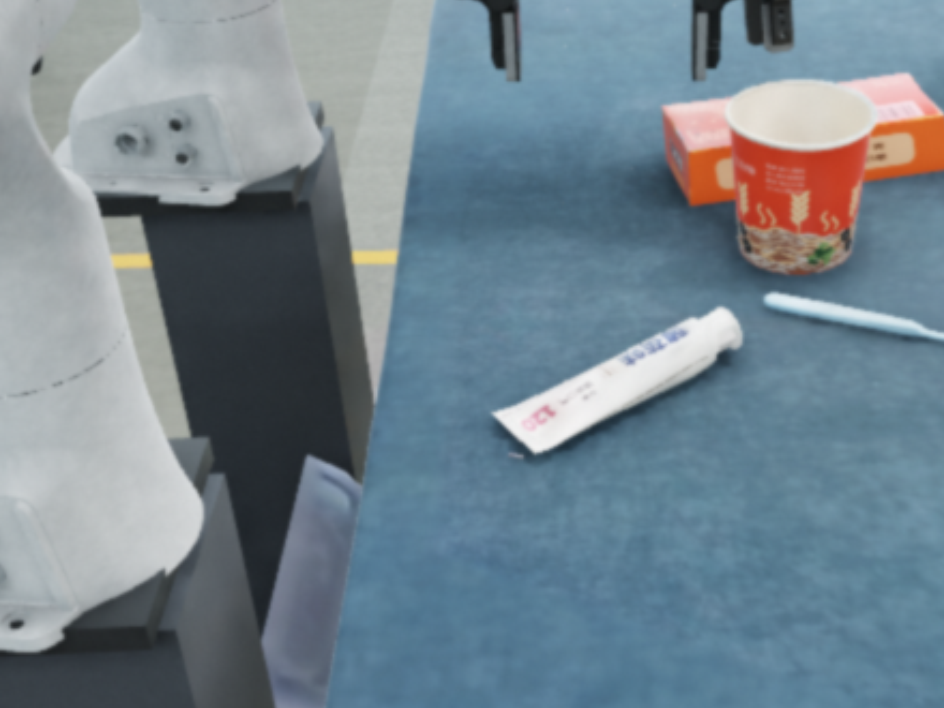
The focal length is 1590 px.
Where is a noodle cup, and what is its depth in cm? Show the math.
Location: (805, 168)
Edges: (801, 79), (801, 274)
Apparent size = 274 - 79 = 195 px
True size: about 15.2 cm
Depth = focal length * true size / apparent size = 1590 * 15.2 / 195 = 123.9 cm
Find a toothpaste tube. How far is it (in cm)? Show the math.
Location: (576, 395)
Edges: (515, 433), (714, 338)
Apparent size = sqrt((714 - 515)^2 + (433 - 338)^2) = 221 px
True size: about 15.1 cm
Depth = focal length * true size / apparent size = 1590 * 15.1 / 221 = 108.6 cm
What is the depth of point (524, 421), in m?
1.028
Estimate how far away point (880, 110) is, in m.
1.310
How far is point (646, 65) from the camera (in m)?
1.524
